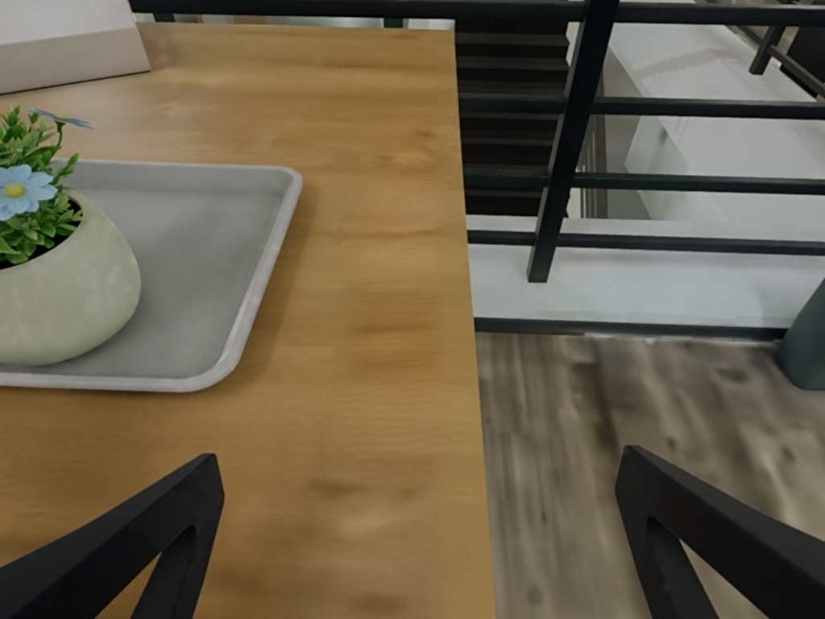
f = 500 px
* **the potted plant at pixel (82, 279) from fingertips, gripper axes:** Left: 0.21 m, down: 0.04 m, forward: 0.21 m.
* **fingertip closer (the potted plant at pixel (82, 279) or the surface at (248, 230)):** The potted plant at pixel (82, 279).
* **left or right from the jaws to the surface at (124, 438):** Left.
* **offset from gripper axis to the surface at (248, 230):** Left: 0.15 m, down: 0.05 m.
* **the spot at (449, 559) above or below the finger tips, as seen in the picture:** Below.
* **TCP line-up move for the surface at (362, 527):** Left: 0.03 m, down: 0.15 m.
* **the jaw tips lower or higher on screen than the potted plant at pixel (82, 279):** Lower.
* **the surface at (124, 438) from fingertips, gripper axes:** Left: 0.18 m, down: 0.13 m, forward: 0.16 m.
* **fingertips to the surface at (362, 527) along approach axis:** 0.11 m.
